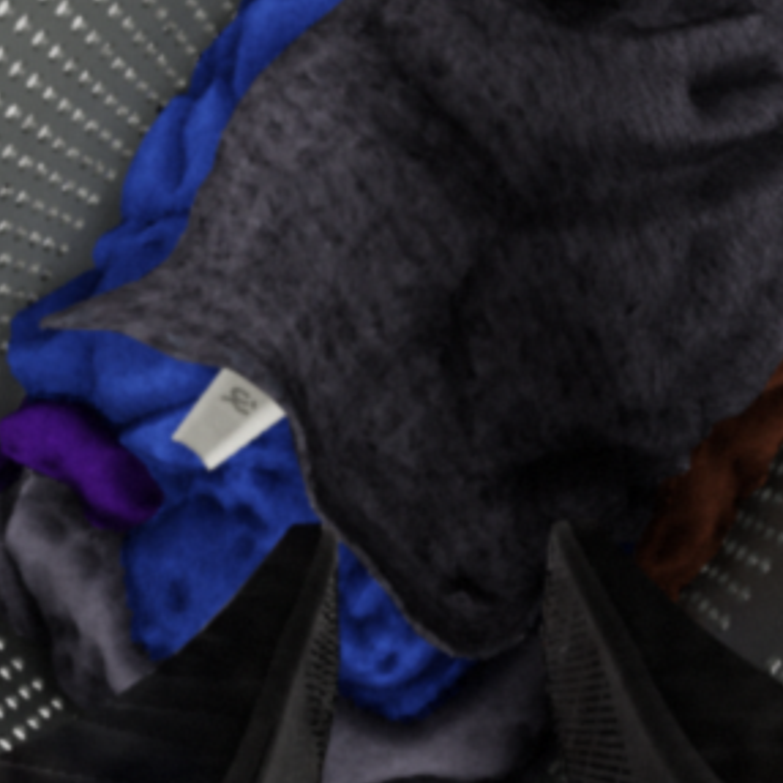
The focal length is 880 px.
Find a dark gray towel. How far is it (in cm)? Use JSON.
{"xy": [511, 143], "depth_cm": 24.1}
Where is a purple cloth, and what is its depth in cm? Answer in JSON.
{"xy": [88, 459], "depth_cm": 27.4}
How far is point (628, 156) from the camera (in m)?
0.242
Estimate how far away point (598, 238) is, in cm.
24.7
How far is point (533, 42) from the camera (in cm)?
24.0
